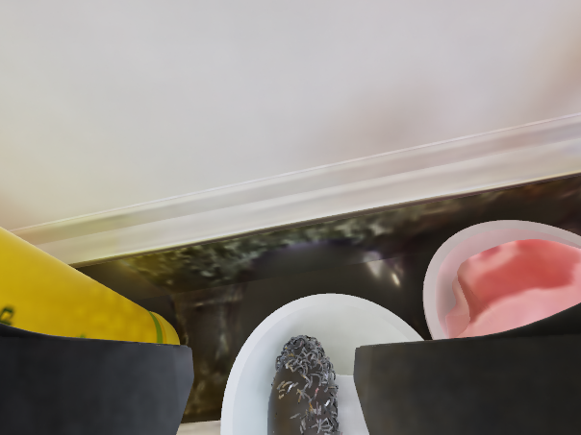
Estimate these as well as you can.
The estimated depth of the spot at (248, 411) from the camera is 151 millimetres.
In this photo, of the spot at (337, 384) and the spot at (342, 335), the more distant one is the spot at (342, 335).
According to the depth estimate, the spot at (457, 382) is 46 millimetres from the camera.
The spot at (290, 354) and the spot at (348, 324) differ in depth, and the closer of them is the spot at (290, 354).
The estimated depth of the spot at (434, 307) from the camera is 149 millimetres.
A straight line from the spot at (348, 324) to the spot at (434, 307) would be 43 millimetres long.
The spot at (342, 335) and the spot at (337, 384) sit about 33 millimetres from each other.
